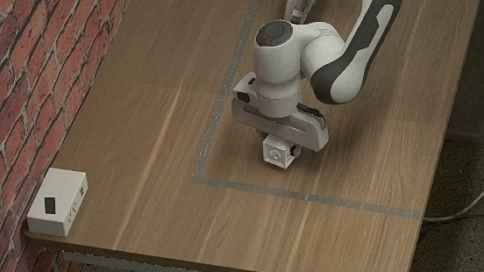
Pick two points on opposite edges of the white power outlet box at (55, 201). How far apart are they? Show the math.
Physical span ≈ 8.5 cm
Endpoints: (37, 193), (78, 211)
Apparent span = sqrt((78 - 37)^2 + (211 - 193)^2) = 45 px
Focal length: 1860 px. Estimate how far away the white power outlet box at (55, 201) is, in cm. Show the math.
Distance = focal length * physical span / apparent span = 1860 * 8.5 / 45 = 351.3 cm
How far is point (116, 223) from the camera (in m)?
3.584
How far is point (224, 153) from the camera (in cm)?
371.2
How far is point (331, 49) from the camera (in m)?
3.453
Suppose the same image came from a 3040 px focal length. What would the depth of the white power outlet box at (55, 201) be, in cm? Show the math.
Distance = focal length * physical span / apparent span = 3040 * 8.5 / 45 = 574.2 cm
